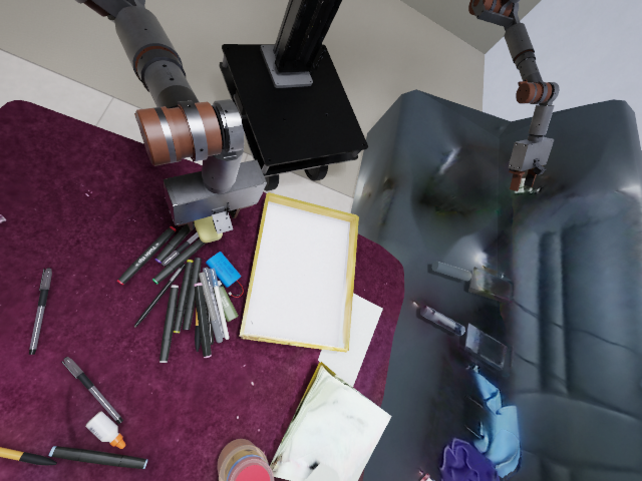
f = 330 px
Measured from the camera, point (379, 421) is 666 mm away.
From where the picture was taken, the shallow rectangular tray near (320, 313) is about 738 mm away.
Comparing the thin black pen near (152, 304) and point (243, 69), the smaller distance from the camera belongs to the thin black pen near (152, 304).
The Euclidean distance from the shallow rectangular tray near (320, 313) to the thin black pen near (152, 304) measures 334 mm.
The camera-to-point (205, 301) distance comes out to 656 mm.
